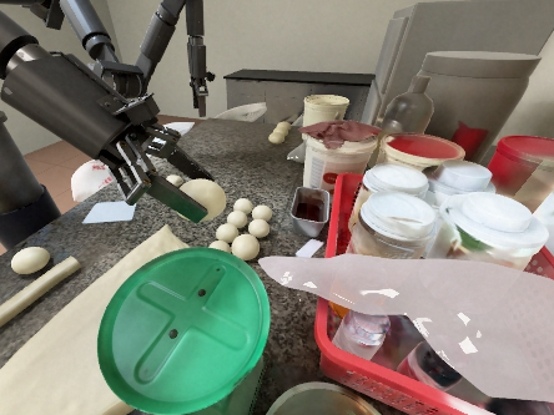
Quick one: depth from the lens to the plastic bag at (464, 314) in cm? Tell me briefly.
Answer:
About 29.9 cm from the camera.
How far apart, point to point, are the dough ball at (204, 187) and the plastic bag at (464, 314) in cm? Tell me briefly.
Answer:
Around 31.4 cm, point to point.
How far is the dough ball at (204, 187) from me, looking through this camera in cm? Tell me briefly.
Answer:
About 27.0 cm from the camera.
